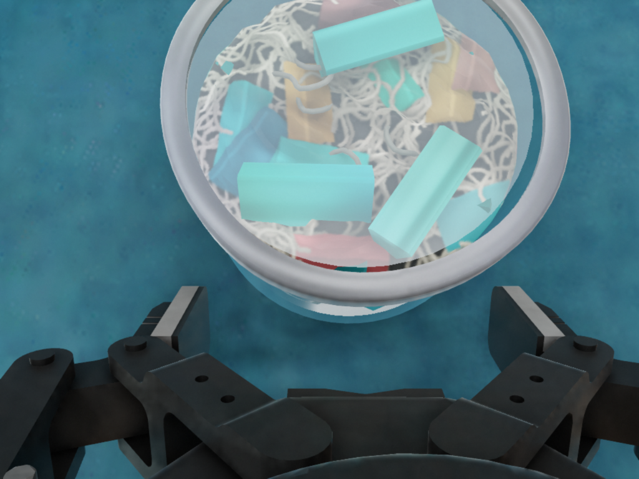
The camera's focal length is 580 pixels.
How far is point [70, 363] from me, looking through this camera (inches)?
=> Roughly 4.9 in.
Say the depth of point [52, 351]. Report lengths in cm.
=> 12.5 cm.
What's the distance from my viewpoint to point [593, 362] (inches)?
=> Approximately 4.9 in.
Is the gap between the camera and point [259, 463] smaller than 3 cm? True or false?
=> false
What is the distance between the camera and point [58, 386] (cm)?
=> Roughly 11.6 cm.
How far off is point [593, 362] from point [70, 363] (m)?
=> It comes to 0.111 m.
